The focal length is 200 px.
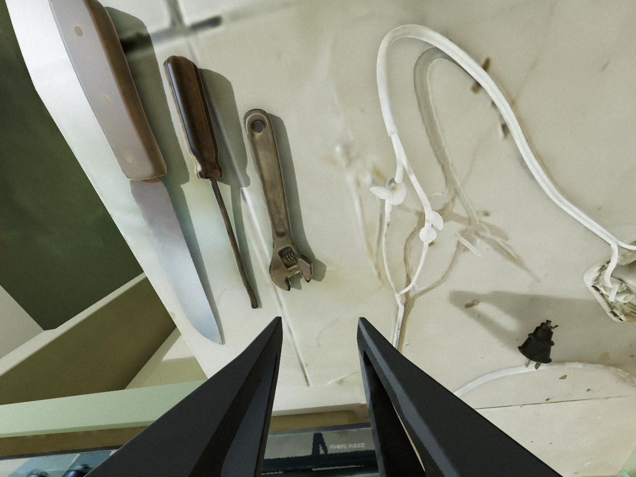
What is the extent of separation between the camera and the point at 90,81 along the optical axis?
14.6 cm

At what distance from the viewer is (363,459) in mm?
267

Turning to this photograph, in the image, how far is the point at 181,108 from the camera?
0.15 metres

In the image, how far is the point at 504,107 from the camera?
0.15 m

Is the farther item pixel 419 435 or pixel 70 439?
pixel 70 439

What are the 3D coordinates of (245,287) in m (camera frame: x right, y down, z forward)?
(-0.080, 0.055, 0.224)

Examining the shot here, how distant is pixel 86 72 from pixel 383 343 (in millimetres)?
256

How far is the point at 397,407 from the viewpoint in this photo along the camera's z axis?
0.185ft

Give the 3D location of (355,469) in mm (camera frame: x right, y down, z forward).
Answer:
(49, 304, 264)

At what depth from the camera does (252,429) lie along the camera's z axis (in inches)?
2.88

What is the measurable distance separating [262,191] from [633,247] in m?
0.33

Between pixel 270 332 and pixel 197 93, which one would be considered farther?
pixel 197 93

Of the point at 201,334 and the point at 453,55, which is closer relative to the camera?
the point at 453,55

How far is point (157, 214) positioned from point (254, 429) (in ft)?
0.66

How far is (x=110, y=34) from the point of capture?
14.1 centimetres

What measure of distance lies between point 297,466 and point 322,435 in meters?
0.09

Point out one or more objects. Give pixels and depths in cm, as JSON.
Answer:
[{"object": "long screwdriver", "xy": [181, 85], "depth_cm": 14.2}, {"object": "white cord", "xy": [423, 32], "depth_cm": 13.2}, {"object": "adjustable wrench", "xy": [258, 141], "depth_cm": 16.5}, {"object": "knife", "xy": [114, 111], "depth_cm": 15.3}]

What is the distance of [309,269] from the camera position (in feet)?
0.68
